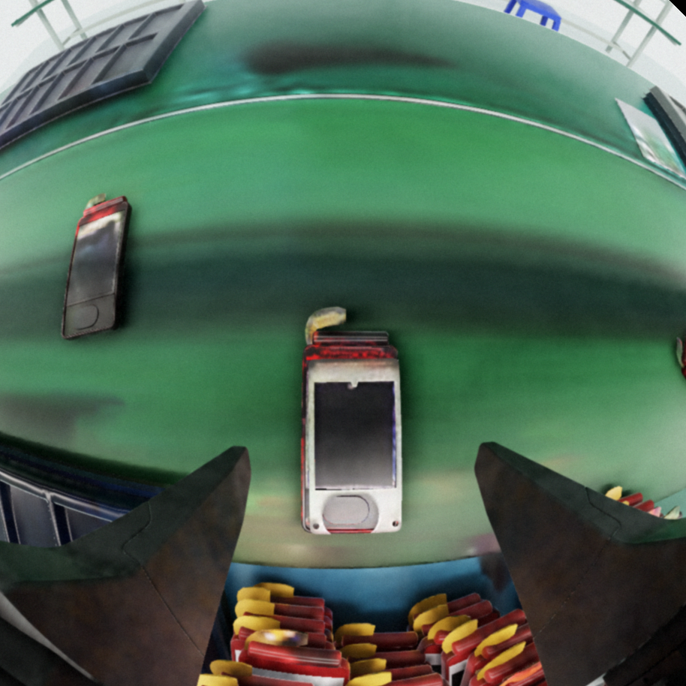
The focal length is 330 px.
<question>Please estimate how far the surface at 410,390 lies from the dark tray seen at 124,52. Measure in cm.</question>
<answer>A straight line from the surface at 410,390 to the dark tray seen at 124,52 would be 56.2 centimetres long.</answer>
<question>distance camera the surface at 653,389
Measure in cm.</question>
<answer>The scene depth at the surface at 653,389 is 19.4 centimetres.</answer>
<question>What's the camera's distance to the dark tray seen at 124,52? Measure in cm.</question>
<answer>From the lens, the dark tray seen at 124,52 is about 27.0 centimetres away.</answer>
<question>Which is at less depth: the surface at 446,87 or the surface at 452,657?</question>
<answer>In this photo, of the surface at 446,87 and the surface at 452,657, the one closer to the camera is the surface at 452,657.</answer>
